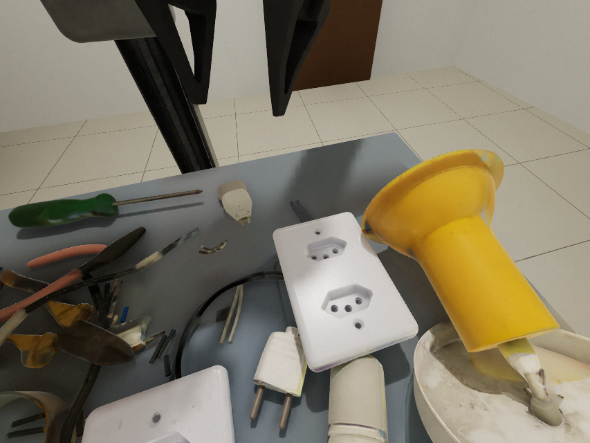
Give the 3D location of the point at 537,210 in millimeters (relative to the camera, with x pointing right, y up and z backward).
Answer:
(1219, 52, -1165)

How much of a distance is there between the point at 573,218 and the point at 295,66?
1.658 metres

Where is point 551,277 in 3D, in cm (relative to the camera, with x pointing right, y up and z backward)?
(104.7, -22.7, -94.0)

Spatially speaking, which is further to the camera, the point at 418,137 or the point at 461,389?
the point at 418,137

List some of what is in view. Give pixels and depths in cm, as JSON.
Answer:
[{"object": "green handled screwdriver", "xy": [62, 214], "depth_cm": 27.8}, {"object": "cream electrical plug", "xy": [237, 202], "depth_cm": 27.9}, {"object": "white double socket plate", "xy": [336, 270], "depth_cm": 19.2}, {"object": "yellow handled wire cutters", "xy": [77, 325], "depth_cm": 19.9}]

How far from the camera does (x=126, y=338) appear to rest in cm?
20.1

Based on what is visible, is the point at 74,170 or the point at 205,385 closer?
the point at 205,385

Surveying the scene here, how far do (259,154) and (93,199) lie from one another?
138.3 centimetres

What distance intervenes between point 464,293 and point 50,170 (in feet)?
7.064

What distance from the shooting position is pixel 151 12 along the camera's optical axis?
15.8cm

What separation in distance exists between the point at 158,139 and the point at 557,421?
2069 mm

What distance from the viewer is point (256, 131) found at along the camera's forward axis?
1.780m

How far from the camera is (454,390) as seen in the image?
0.142m

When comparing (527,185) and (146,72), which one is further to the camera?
(527,185)

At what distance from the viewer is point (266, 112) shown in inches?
77.18

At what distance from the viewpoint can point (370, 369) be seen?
0.495 feet

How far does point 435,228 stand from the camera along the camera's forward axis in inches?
6.37

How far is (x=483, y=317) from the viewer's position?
0.132 metres
